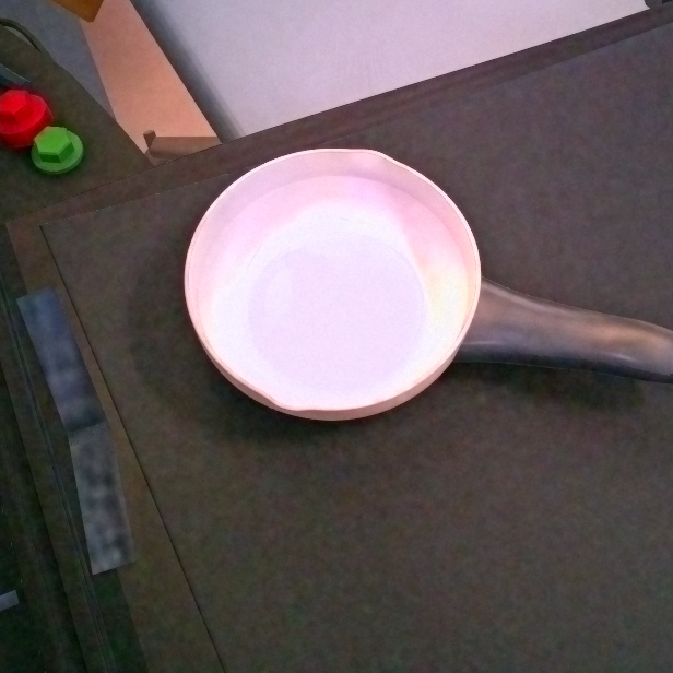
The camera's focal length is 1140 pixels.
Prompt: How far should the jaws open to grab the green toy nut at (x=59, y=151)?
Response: 2.9 cm

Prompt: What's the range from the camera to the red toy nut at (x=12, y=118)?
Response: 63.7 cm

